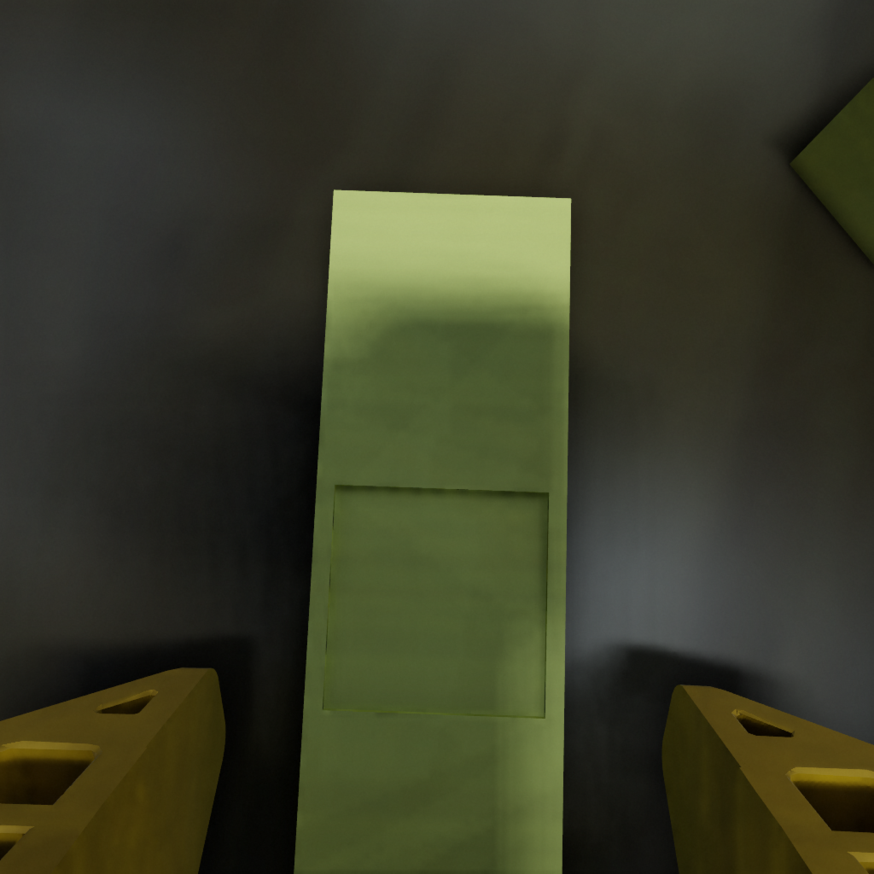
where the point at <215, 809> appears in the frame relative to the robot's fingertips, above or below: Below.
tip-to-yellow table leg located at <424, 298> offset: Left by 0.3 cm / up by 4.8 cm / forward by 1.8 cm.
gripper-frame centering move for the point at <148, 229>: Left by 5.1 cm / up by 5.0 cm.
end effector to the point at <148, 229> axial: 5.3 cm.
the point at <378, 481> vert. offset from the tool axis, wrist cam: Up by 3.0 cm.
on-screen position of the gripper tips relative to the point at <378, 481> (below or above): Below.
